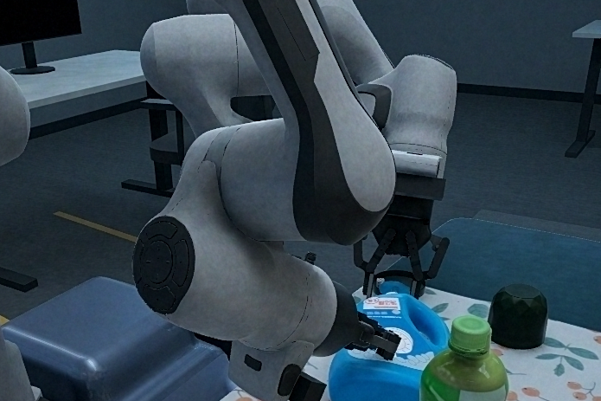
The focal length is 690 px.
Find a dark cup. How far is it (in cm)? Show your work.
Location: (528, 307)
Opposite edges: (513, 348), (523, 283)
Size in the image = √((523 − 513)² + (348 − 283)²) = 66 px
Actual size ≈ 9.0 cm
Depth = focal length × actual size ÷ size in the image = 690 × 9.0 ÷ 66 = 94.1 cm
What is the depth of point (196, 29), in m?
0.908
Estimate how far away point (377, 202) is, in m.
0.493
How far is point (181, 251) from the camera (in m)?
0.488
